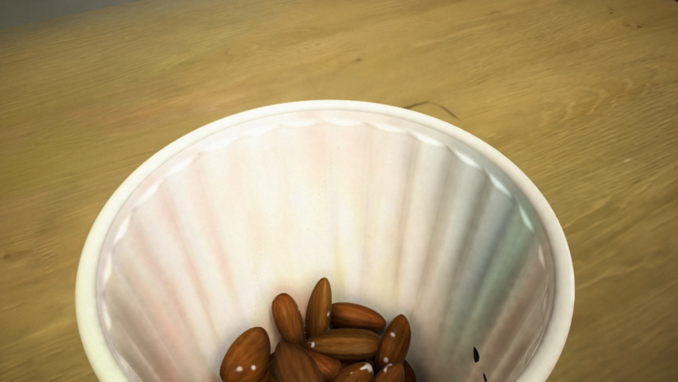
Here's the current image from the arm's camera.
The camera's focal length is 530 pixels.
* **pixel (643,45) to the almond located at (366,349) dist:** 366 mm
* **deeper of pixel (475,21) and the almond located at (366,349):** pixel (475,21)
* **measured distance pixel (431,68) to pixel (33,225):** 271 mm
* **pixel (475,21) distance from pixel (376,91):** 140 mm
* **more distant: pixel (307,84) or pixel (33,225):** pixel (307,84)
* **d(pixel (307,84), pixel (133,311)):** 269 mm
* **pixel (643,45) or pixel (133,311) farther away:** pixel (643,45)
